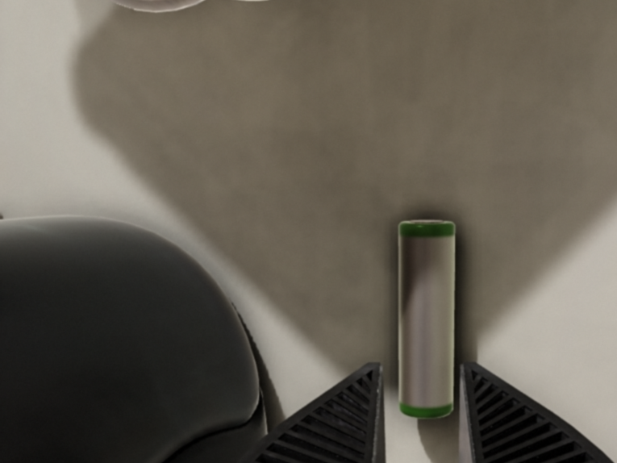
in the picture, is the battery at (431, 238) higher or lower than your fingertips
higher
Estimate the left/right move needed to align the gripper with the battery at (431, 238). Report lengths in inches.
0.1 right
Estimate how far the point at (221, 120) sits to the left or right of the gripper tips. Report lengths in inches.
2.1 left
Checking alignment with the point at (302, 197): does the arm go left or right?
left
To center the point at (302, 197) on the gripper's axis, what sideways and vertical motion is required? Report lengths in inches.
1.2 left, 1.3 up
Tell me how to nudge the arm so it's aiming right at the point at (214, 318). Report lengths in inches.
2.1 left, 0.3 up
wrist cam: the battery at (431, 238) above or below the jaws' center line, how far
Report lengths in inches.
1.2 up
